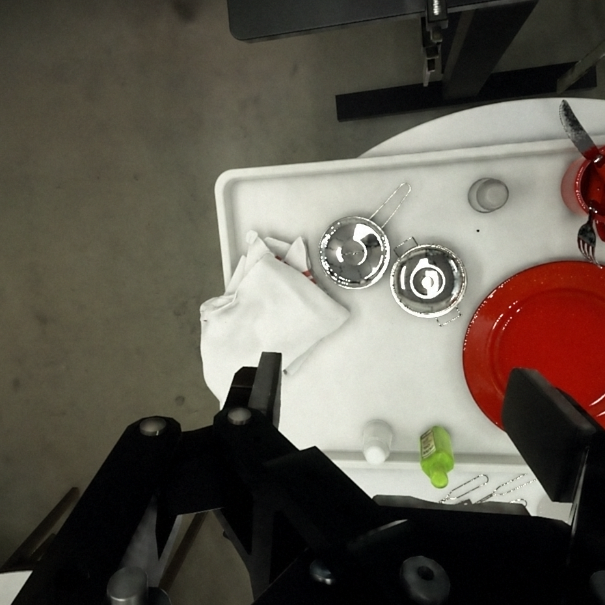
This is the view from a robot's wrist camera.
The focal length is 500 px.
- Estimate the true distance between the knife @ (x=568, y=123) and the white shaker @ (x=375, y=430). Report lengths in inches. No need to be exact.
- Approx. 18 in
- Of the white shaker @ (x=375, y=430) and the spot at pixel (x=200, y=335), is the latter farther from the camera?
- Yes
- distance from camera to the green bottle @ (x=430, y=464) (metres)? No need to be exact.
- Approx. 0.66 m
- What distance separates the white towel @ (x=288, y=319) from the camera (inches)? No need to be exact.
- Approx. 27 in
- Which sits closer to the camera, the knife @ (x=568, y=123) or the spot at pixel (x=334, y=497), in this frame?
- The spot at pixel (x=334, y=497)
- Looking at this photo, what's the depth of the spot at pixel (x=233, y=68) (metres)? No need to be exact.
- Approx. 1.41 m
